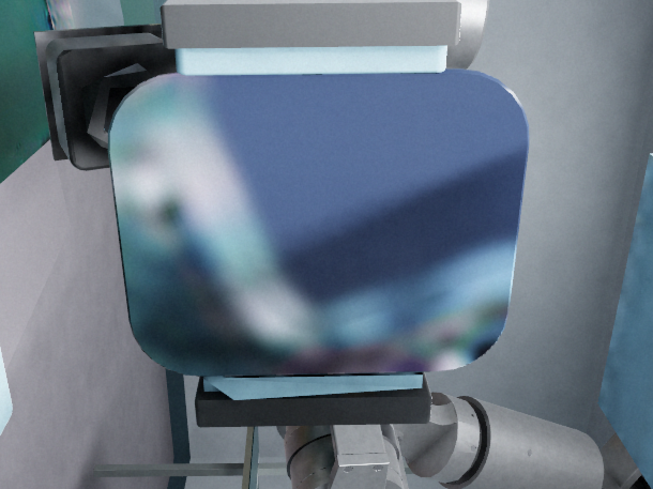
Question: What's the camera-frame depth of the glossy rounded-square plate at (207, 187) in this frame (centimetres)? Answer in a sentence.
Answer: The glossy rounded-square plate at (207, 187) is at a depth of 8.2 cm.

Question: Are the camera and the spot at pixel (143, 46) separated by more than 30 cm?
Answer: no

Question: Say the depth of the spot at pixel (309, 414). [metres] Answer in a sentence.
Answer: The camera is separated from the spot at pixel (309, 414) by 0.094 m.

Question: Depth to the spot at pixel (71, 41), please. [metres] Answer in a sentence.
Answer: Measured from the camera, the spot at pixel (71, 41) is 0.146 m away.

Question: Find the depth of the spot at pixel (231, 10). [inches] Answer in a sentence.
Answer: In this image, the depth of the spot at pixel (231, 10) is roughly 2.9 in.

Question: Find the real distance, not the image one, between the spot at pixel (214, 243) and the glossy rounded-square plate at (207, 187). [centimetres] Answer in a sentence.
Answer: From the spot at pixel (214, 243) to the glossy rounded-square plate at (207, 187) it is 0.7 cm.

